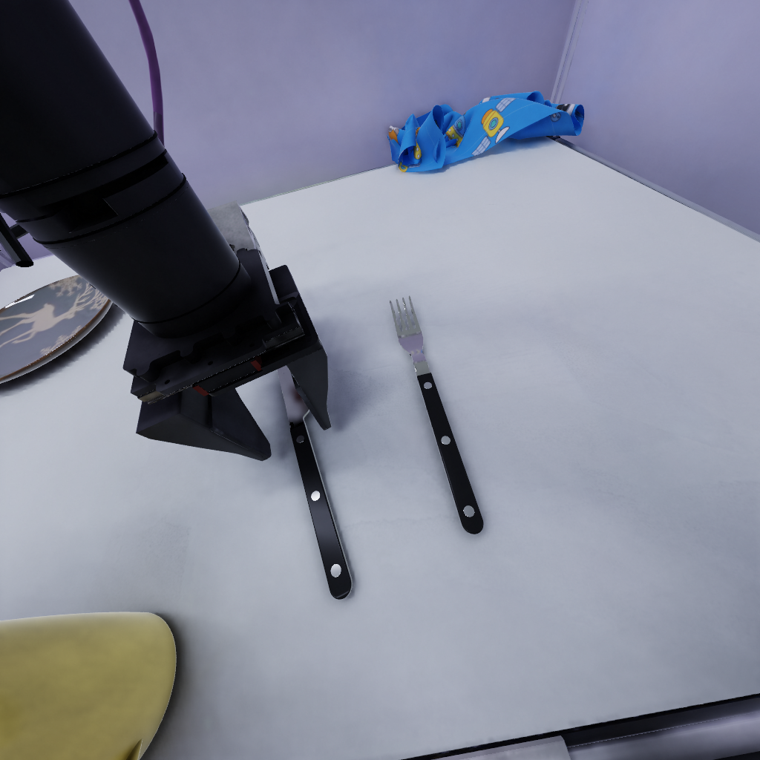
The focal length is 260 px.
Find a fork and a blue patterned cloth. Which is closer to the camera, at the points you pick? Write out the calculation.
Fork: at (457, 478), depth: about 17.2 cm
Blue patterned cloth: at (439, 147), depth: about 44.7 cm
Comparison: 17.2 < 44.7
Closer to the camera: fork
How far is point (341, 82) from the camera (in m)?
0.476
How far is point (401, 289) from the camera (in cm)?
29.9
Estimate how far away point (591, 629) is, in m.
0.130
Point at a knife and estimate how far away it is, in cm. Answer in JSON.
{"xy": [309, 471], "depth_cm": 19.1}
